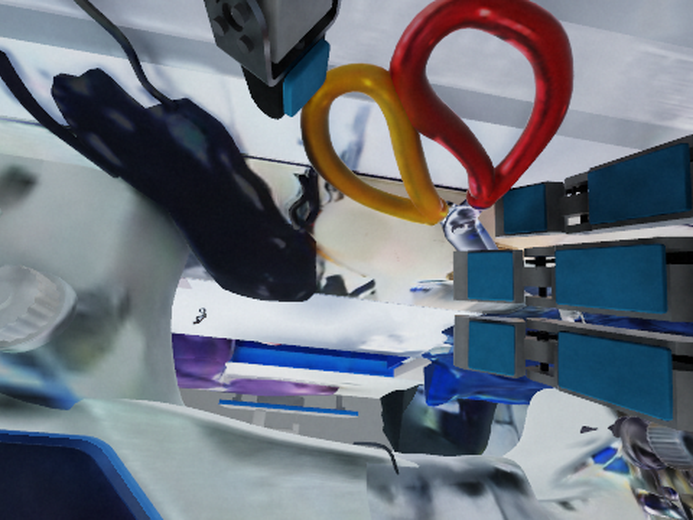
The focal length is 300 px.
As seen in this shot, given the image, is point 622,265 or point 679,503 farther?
point 679,503

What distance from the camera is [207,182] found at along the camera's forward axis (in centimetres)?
17.4

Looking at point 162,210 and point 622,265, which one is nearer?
point 622,265

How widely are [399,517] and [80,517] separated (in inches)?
4.94

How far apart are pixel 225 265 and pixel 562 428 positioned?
0.894 feet

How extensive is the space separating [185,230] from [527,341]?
214 millimetres

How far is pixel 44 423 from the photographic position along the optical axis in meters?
0.119

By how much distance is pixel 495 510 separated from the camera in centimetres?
14.7

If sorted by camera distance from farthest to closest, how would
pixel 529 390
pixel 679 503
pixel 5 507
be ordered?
pixel 529 390
pixel 679 503
pixel 5 507

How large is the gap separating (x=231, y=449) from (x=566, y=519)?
163 mm

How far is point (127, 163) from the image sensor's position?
16.1cm

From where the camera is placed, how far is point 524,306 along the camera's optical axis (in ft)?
1.082

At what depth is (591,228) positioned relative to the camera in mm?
139

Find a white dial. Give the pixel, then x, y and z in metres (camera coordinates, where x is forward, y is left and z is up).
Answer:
[0,306], at (0.115, 0.144, -0.019)

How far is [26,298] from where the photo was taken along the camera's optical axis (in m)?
0.120

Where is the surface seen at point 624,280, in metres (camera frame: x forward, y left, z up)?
(0.109, -0.092, -0.007)

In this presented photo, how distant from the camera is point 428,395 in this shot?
59.5 centimetres

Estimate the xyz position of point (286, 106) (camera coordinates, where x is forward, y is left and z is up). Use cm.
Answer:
(10.2, 2.1, 5.2)

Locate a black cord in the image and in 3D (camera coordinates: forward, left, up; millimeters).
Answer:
(110, 29), at (106, 88, 85)
